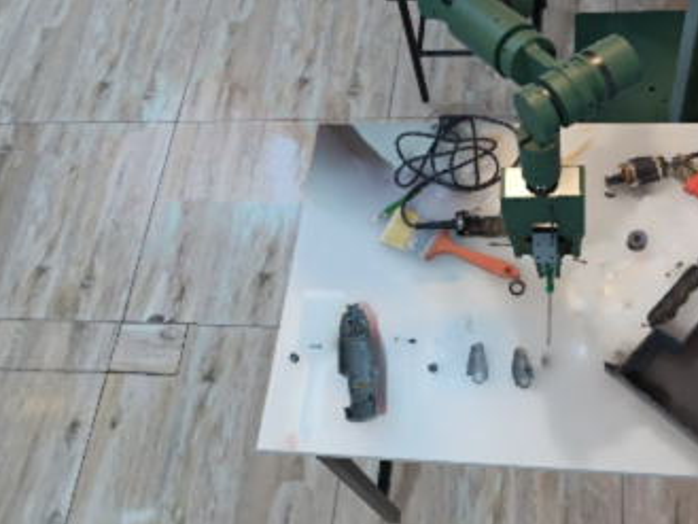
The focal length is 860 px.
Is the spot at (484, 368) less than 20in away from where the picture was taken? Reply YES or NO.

NO.

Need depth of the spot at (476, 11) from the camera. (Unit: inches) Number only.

35.8

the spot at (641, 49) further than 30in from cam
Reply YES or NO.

YES.

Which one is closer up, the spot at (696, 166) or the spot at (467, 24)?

spot at (467, 24)

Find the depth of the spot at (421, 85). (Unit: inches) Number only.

86.3

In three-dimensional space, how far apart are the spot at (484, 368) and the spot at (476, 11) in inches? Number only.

18.3

